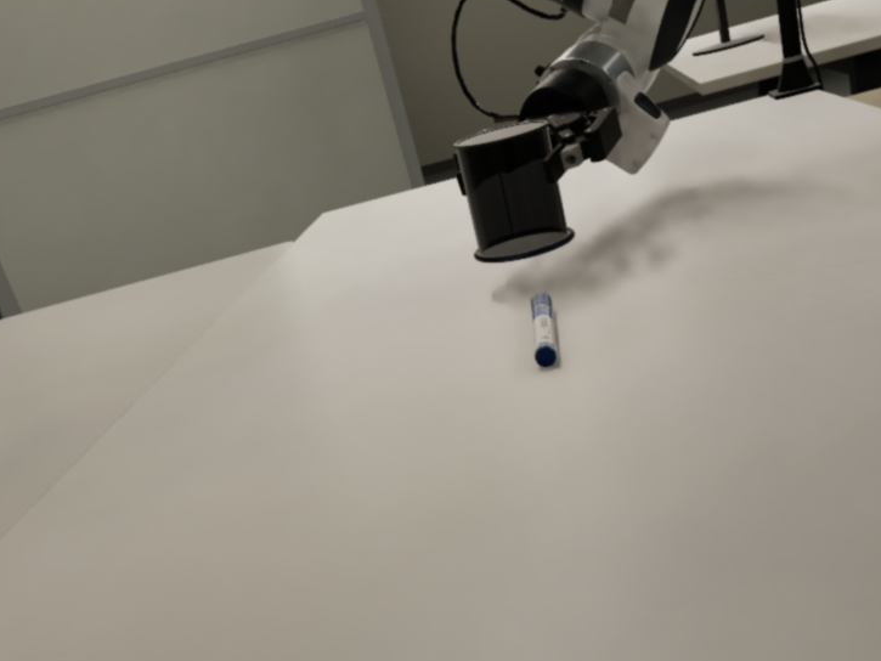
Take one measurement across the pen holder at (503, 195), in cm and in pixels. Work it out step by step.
Real size: about 11.8 cm
Opposite edges: (497, 128), (527, 257)
Size in pixels = sqrt((527 - 497)^2 + (257 - 128)^2) = 132 px
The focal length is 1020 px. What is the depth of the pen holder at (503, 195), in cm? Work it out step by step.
Depth = focal length * real size / size in pixels = 1020 * 11.8 / 132 = 91.2 cm
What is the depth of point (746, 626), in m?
0.378
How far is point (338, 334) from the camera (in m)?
0.944
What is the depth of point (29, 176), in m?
1.857
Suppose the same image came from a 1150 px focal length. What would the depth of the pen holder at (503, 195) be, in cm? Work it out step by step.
Depth = focal length * real size / size in pixels = 1150 * 11.8 / 132 = 102.8 cm
